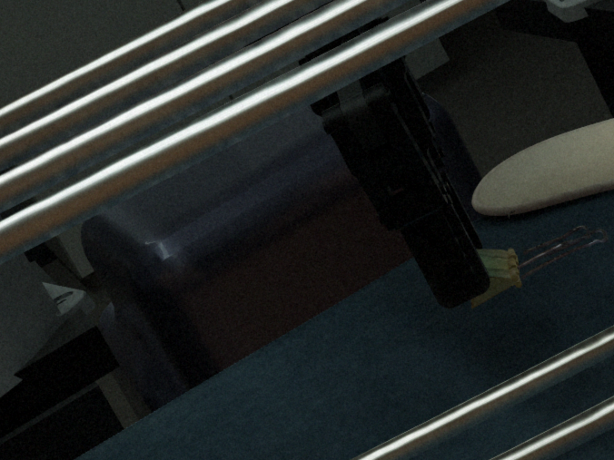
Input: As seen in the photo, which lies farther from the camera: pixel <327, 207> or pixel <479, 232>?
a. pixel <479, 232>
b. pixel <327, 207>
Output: b
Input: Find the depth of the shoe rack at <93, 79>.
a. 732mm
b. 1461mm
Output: a
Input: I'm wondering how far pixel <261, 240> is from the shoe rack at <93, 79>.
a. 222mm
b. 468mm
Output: b
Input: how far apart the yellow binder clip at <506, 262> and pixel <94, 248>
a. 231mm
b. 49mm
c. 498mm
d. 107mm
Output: c
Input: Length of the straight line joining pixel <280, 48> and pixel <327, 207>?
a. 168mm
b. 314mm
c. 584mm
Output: c
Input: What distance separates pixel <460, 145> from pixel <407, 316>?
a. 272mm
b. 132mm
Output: a
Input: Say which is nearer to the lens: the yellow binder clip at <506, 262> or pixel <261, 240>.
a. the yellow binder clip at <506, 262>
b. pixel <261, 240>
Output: a
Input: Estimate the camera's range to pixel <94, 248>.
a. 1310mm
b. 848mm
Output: a
